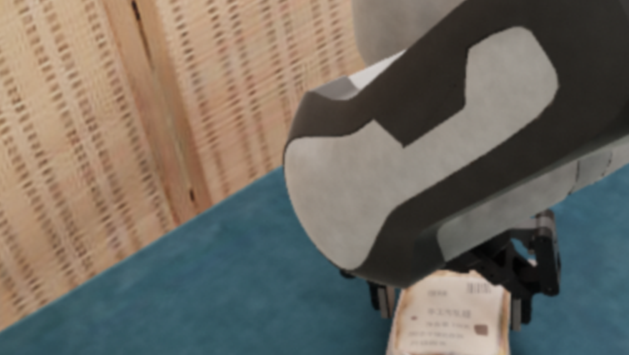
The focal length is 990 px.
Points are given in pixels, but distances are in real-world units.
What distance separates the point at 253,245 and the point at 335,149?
0.441 metres

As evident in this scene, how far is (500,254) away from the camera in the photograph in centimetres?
66.9

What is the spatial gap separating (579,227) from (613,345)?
11.7 cm

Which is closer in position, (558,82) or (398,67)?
(558,82)

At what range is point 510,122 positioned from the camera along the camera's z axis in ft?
1.016

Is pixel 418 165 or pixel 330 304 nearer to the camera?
pixel 418 165

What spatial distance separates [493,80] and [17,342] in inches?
23.54

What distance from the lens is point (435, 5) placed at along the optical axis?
48.3 cm

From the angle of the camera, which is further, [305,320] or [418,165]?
[305,320]

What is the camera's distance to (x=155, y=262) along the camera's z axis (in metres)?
0.842

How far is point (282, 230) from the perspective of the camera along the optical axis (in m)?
0.848

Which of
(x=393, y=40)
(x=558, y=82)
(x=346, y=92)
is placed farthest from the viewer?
(x=393, y=40)

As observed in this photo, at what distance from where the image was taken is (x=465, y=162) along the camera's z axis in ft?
1.112

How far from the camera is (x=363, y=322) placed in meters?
0.768

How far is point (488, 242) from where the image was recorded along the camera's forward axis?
64.0cm

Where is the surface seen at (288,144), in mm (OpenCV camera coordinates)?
(-12, -15, 448)

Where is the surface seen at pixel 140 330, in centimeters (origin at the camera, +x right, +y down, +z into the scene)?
(-14.0, 12.3, 79.1)

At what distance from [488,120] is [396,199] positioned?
7.7 cm

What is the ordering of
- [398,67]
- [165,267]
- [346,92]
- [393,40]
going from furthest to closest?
[165,267] → [393,40] → [346,92] → [398,67]

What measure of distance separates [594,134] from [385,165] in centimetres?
10.9

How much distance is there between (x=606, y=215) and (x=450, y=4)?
39.3cm

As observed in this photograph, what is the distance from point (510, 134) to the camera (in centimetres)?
31.3

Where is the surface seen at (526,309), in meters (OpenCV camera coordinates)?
(0.146, 0.090, 0.684)
